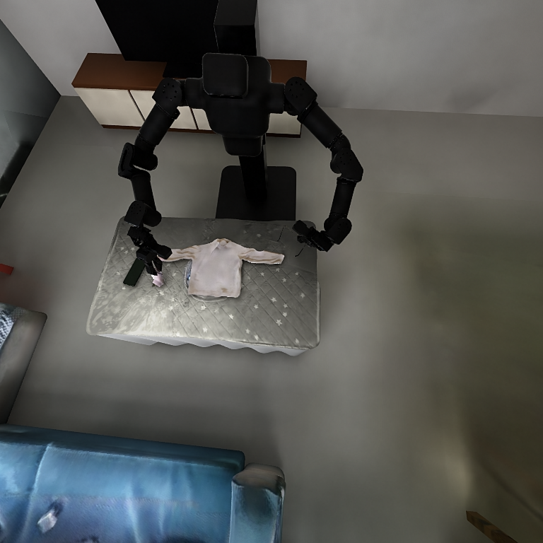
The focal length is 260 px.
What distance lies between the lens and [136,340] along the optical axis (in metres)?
1.62

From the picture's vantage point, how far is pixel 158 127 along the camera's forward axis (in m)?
1.04

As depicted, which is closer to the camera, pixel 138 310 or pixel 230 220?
pixel 138 310

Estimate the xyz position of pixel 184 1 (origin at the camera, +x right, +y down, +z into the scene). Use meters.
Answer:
(-0.609, -1.881, 1.788)

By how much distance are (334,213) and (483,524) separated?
1.81m

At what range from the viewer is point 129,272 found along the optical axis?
1.37 meters

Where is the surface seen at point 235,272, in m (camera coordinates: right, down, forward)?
(-0.193, 0.006, 1.360)

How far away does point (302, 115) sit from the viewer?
0.99m

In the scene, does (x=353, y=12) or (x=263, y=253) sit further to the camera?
(x=353, y=12)

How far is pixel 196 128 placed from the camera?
2.48 m

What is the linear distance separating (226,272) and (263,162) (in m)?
0.71

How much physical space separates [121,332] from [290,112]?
127.0 cm

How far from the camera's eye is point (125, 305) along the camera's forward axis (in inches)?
51.82

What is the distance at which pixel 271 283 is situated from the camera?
1339 millimetres

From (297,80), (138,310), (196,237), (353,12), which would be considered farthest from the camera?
(353,12)

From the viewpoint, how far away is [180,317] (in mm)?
1288

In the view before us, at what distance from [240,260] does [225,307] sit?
261 mm
